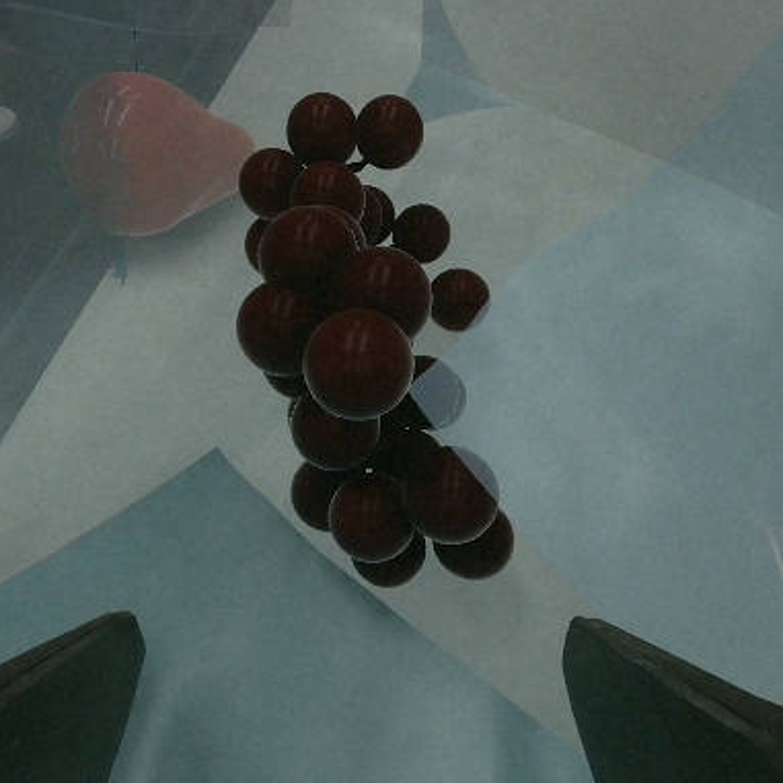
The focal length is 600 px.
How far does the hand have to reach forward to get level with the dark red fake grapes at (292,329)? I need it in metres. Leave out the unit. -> 0.036
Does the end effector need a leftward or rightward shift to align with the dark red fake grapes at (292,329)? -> left
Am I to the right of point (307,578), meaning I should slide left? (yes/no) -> yes
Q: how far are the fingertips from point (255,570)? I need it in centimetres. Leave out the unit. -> 5.6
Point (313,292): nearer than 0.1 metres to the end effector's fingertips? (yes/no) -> yes
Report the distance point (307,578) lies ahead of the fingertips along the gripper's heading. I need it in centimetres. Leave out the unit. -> 3.5
